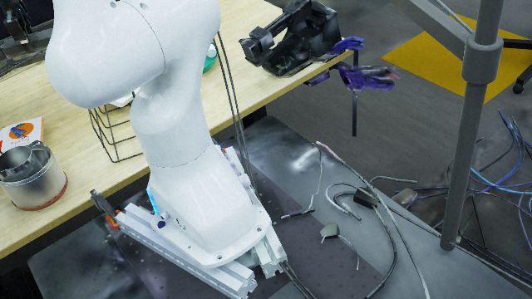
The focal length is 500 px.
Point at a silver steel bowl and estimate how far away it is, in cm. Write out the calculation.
Location: (41, 188)
Endpoints: (12, 202), (59, 165)
Span in the image = sqrt((59 - 12)**2 + (202 - 165)**2) = 60 px
Real span ~ 11.6 cm
Depth = focal length * real span / span in the image = 500 * 11.6 / 60 = 96.7 cm
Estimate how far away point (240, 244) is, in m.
0.804
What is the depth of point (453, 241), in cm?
80.3
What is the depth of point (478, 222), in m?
1.732
